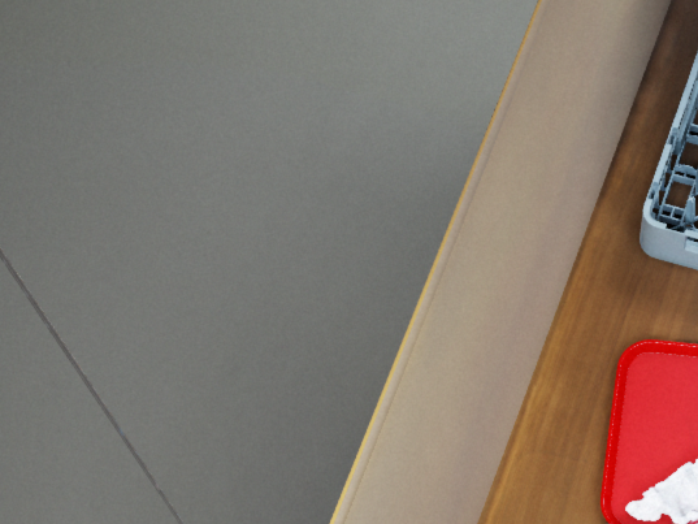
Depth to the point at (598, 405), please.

About 3.14 meters.

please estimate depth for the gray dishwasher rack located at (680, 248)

About 3.17 meters.

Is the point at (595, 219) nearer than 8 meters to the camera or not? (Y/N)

Y.

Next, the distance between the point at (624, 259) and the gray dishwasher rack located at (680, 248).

About 0.10 meters.

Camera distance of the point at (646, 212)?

About 3.14 meters.

